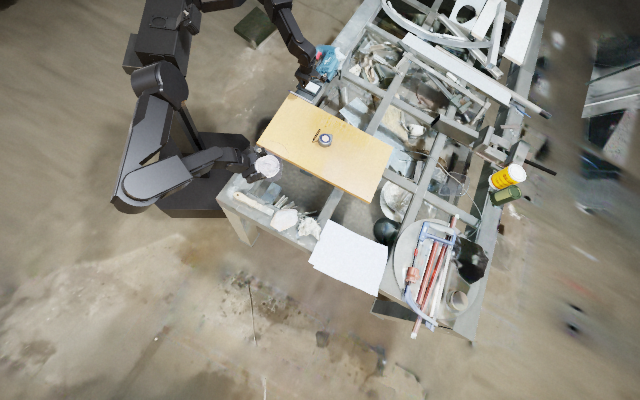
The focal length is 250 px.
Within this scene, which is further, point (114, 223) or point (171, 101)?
point (114, 223)

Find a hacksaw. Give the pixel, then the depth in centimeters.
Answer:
[439, 227], 116.4 centimeters

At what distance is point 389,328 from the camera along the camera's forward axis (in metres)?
1.90

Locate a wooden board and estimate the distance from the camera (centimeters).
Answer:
(355, 162), 121.1 centimeters

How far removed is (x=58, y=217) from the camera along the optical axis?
1735mm

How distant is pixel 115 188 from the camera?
62.5cm

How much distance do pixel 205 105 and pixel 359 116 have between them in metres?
1.42

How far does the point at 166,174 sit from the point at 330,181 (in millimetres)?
658

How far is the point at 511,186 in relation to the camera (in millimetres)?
1230

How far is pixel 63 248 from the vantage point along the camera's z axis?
66.19 inches

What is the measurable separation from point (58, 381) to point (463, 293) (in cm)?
225.3

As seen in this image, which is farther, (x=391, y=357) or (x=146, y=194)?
(x=391, y=357)

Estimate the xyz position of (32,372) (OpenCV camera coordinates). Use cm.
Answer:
(-165.3, 99.2, 145.6)

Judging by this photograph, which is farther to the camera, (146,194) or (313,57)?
(313,57)

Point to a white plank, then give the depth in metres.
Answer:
(431, 50), 1.587 metres

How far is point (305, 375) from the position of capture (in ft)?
5.58

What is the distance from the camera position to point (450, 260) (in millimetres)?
1150

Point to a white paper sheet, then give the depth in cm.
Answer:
(339, 248), 107.6 cm

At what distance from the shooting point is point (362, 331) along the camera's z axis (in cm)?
185.9

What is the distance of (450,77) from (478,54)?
1.058ft

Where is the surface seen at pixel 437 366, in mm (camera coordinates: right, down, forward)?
(871, 1234, 1876)

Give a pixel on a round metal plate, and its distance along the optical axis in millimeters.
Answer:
[406, 239], 1147 millimeters
